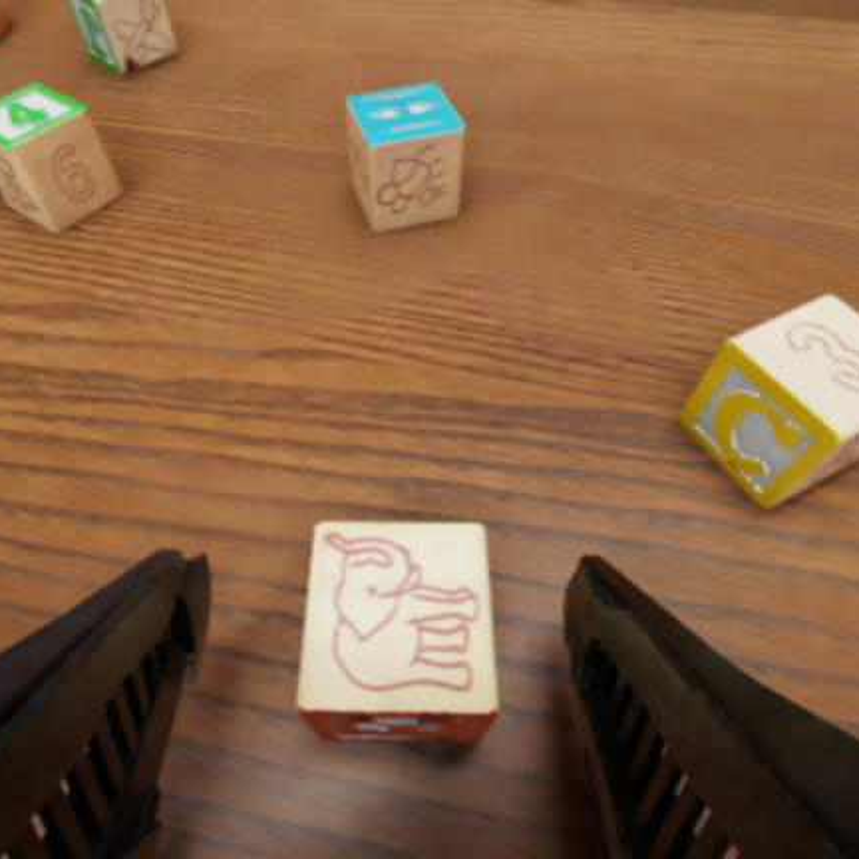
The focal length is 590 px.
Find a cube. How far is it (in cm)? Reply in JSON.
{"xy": [434, 645], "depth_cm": 9.0}
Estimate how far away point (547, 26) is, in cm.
28.1
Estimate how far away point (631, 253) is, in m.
0.19
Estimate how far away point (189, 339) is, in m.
0.17
